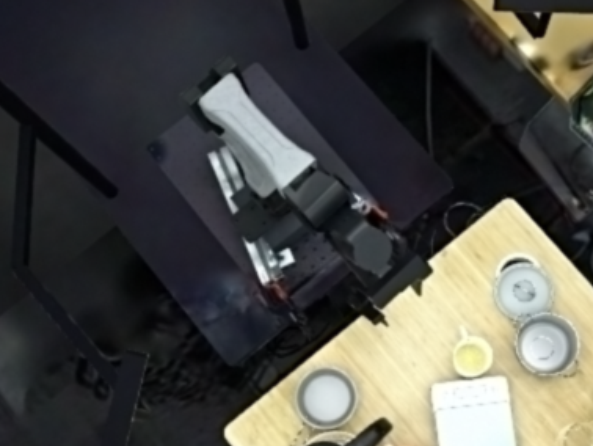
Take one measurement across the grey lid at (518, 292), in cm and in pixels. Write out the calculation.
Real size ~ 12.0 cm
Edges: (495, 302), (550, 279)
Size in the image = sqrt((550 - 495)**2 + (302 - 279)**2) = 60 px
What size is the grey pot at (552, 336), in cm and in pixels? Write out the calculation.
Real size ~ 12.5 cm
Edges: (545, 312), (545, 376)
Size in the image = 376 - 312 = 64 px
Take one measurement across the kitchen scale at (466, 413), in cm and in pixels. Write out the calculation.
Real size ~ 15.0 cm
Edges: (436, 436), (514, 426)
Size in the image = sqrt((514 - 436)**2 + (436 - 426)**2) = 79 px
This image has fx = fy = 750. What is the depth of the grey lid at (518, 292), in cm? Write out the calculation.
Distance = focal length * real size / size in the image = 750 * 12.0 / 60 = 150.0 cm
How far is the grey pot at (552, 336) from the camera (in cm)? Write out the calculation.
Distance = focal length * real size / size in the image = 750 * 12.5 / 64 = 146.5 cm
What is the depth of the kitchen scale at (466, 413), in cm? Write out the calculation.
Distance = focal length * real size / size in the image = 750 * 15.0 / 79 = 142.4 cm
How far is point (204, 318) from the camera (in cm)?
153.9
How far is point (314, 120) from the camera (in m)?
1.60
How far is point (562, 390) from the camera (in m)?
1.47
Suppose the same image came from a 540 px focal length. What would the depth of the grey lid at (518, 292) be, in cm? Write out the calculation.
Distance = focal length * real size / size in the image = 540 * 12.0 / 60 = 108.0 cm
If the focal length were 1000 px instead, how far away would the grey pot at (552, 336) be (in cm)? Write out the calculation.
Distance = focal length * real size / size in the image = 1000 * 12.5 / 64 = 195.3 cm
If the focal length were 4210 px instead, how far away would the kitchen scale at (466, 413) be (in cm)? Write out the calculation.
Distance = focal length * real size / size in the image = 4210 * 15.0 / 79 = 799.4 cm
